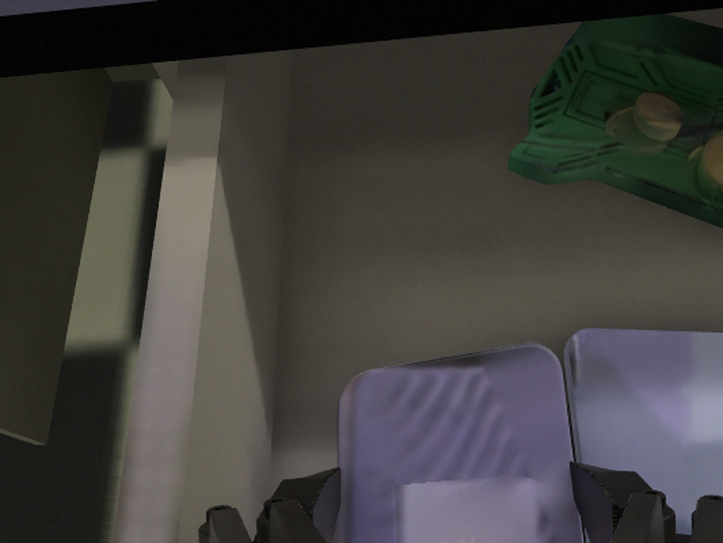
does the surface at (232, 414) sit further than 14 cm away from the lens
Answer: Yes
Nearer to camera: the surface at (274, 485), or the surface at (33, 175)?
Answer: surface at (274, 485)
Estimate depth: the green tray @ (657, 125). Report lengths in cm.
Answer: 28.9
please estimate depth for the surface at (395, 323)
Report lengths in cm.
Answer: 29.2
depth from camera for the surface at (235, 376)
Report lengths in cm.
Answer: 23.3
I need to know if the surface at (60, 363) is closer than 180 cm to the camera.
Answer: Yes
